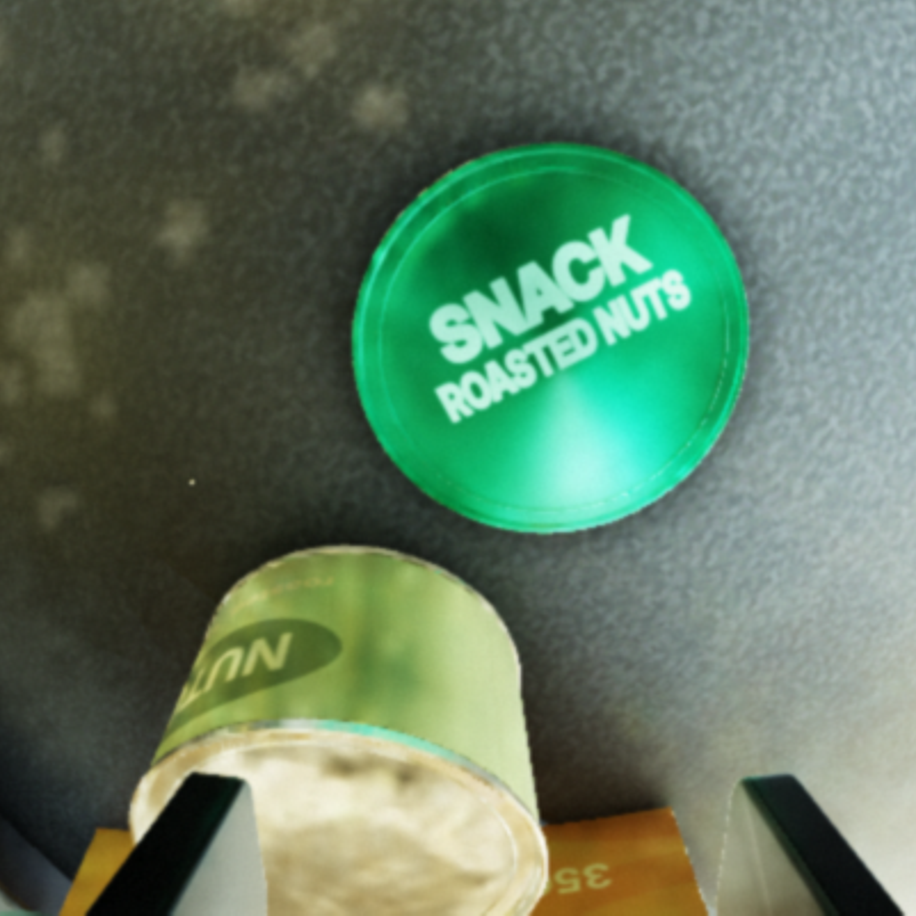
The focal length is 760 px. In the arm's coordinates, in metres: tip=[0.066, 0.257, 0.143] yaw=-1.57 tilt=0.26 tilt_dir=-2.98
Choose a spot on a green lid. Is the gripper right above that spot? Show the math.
Green lid: pixel (556, 384)
Spot straight below the gripper: (466, 493)
Offset right in the picture ≈ 0.019 m
Offset up in the picture ≈ 0.025 m
Picture right, in the arm's axes = (cos(yaw), sin(yaw)) = (cos(-1.57), sin(-1.57)) = (0.001, -1.000)
Picture up, in the arm's axes = (-sin(yaw), cos(yaw)) = (1.000, 0.001)
Move = offset right × picture right + offset up × picture up = 0.019 × (0.001, -1.000) + 0.025 × (1.000, 0.001) = (0.025, -0.019) m
New position = tip + move = (0.066, 0.257) + (0.025, -0.019) = (0.091, 0.238) m
Length of the move = √(0.025² + (-0.019)²) = 0.031 m
Lined up (within 0.02 m)? 0.031 ≥ 0.02, so no
